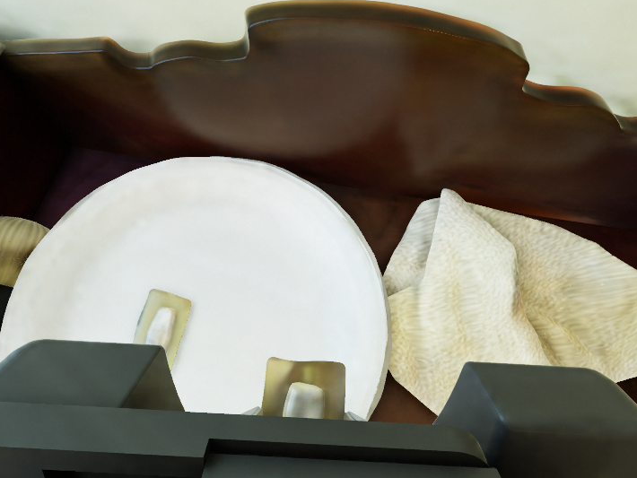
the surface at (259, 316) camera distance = 26.3 centimeters
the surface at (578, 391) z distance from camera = 4.7 centimeters
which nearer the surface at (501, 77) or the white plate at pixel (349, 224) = The surface at (501, 77)
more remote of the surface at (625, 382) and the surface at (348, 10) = The surface at (625, 382)
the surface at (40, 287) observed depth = 24.7 centimeters
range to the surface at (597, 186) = 28.1 centimeters
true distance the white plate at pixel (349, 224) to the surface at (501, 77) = 13.3 centimeters
